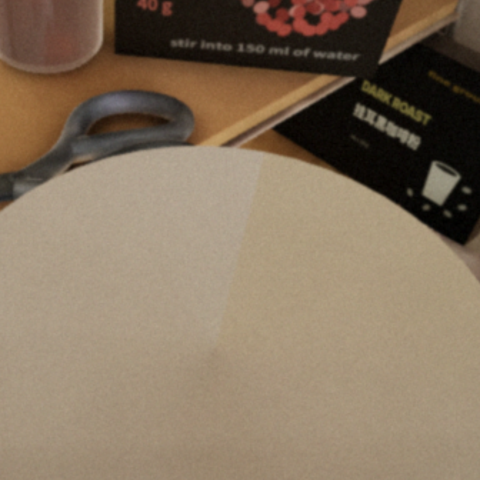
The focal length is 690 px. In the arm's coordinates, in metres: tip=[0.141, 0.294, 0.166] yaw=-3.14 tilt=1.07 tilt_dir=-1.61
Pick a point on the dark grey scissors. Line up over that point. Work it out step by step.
Dark grey scissors: pixel (175, 132)
Spot straight below the gripper: below the image
Offset right in the image: about 0.005 m
Offset up in the image: about 0.241 m
Image right, in the arm's axes = (cos(yaw), sin(yaw)) = (cos(-3.14), sin(-3.14)) = (-1.000, -0.002)
Image up, in the arm's axes = (-sin(yaw), cos(yaw)) = (0.002, -1.000)
Move = offset right * image right + offset up * image up = 0.005 * (-1.000, -0.002) + 0.241 * (0.002, -1.000) = (-0.005, -0.241) m
Goal = tip + move = (0.141, 0.294) + (-0.005, -0.241) = (0.136, 0.053) m
Distance to move = sqrt((-0.005)^2 + (-0.241)^2) = 0.241 m
Lined up before moving (within 0.02 m)? 0.241 >= 0.02, so no
